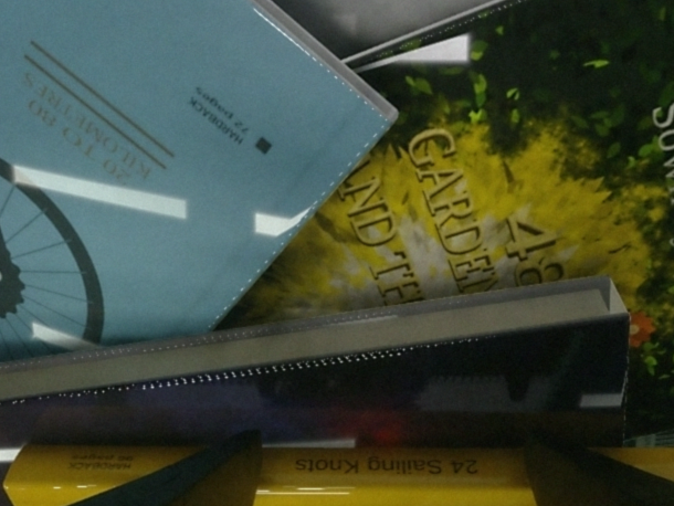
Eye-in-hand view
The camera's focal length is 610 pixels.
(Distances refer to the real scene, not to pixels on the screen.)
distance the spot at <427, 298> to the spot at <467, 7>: 3.4 in
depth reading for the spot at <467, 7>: 6.6 in
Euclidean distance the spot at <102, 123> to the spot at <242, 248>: 1.9 in
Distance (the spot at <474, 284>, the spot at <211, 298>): 3.1 in
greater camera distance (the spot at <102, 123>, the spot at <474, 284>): The spot at <474, 284>
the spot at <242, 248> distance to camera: 6.5 in
